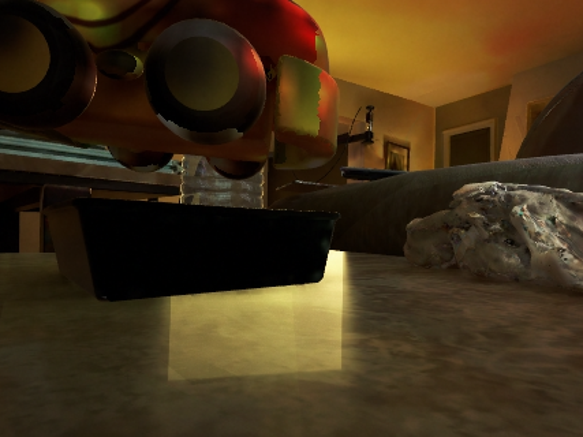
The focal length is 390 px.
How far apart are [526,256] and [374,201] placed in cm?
39.1

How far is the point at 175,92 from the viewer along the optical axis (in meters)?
0.093

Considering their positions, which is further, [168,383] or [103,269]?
[103,269]

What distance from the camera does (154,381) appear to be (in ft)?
0.327

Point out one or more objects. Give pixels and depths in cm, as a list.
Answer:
- crumpled off-white cloth (473, 242): 32.7 cm
- black tray (92, 258): 19.4 cm

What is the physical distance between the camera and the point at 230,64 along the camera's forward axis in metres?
0.094

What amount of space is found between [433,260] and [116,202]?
1.021ft

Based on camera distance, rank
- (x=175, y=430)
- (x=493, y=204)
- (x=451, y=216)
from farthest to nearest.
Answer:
1. (x=451, y=216)
2. (x=493, y=204)
3. (x=175, y=430)

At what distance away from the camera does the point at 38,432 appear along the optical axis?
0.076m

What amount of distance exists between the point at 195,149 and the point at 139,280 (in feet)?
0.295

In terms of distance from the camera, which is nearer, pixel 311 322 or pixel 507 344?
pixel 507 344

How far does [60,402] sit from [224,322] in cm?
7.6

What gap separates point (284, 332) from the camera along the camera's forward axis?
0.147m

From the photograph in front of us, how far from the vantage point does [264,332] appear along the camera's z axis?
0.146 meters

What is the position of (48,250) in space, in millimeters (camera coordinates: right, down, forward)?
(-436, 58, 721)

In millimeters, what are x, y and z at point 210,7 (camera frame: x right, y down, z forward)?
(-21, -56, 104)

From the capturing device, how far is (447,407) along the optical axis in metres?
0.084

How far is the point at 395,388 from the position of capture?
0.095 m
